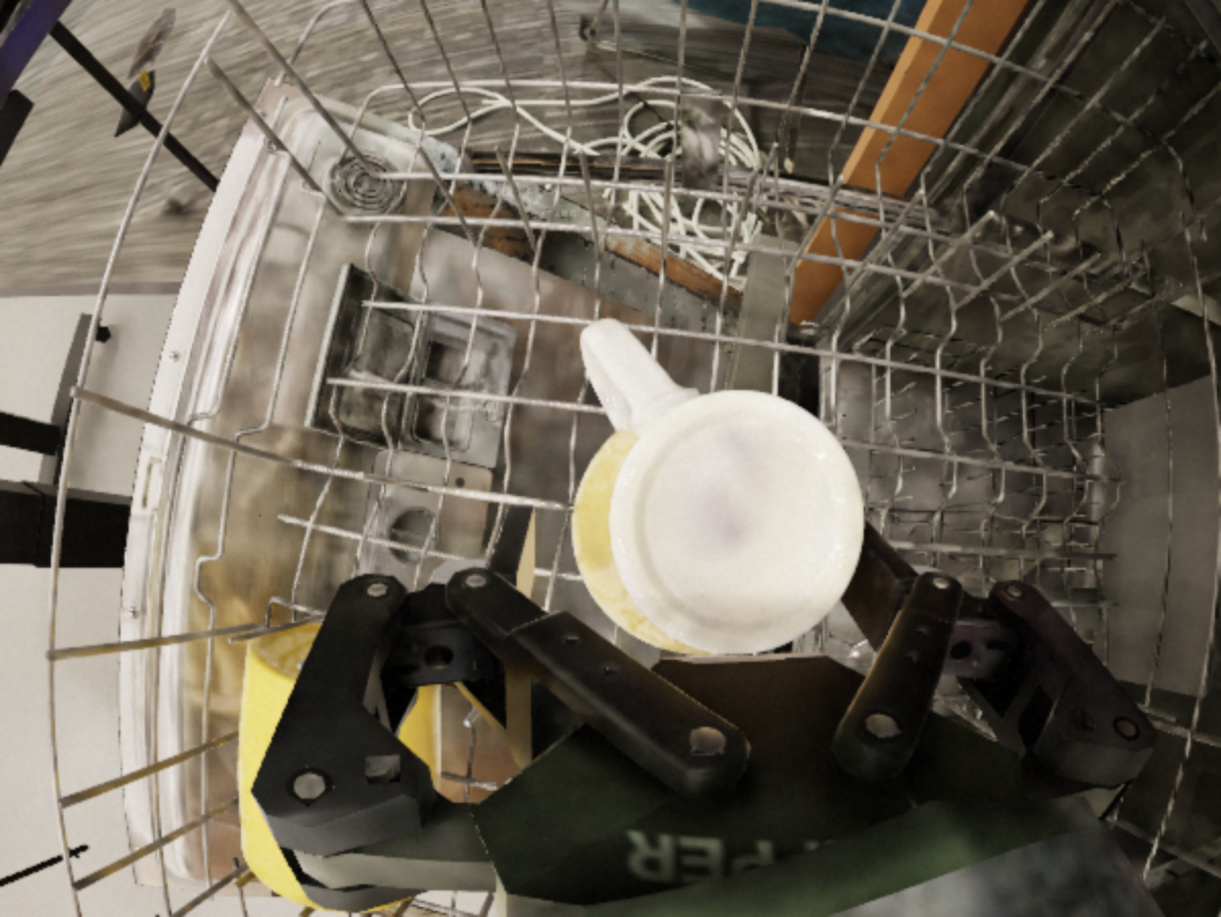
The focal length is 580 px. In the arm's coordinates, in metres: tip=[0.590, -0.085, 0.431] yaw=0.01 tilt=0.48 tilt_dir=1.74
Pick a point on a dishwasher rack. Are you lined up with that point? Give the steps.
Dishwasher rack: pixel (1148, 440)
Where the gripper would land: (647, 528)
Error right in the picture ≈ 0.279 m
Error up in the picture ≈ 0.041 m
Picture right, in the arm's axes = (cos(yaw), sin(yaw)) = (cos(0.01), sin(0.01)) = (1.000, 0.010)
Picture up, in the arm's axes = (-sin(yaw), cos(yaw)) = (-0.010, 1.000)
Move = error right · picture right + error up · picture up = 0.279 · (1.000, 0.010) + 0.041 · (-0.010, 1.000) = (0.279, 0.044) m
Target = tip + move = (0.590, -0.085) + (0.279, 0.044) = (0.869, -0.041) m
Length of the move = √(0.279² + 0.044²) = 0.282 m
Lined up (within 0.02 m)? 0.282 ≥ 0.02, so no
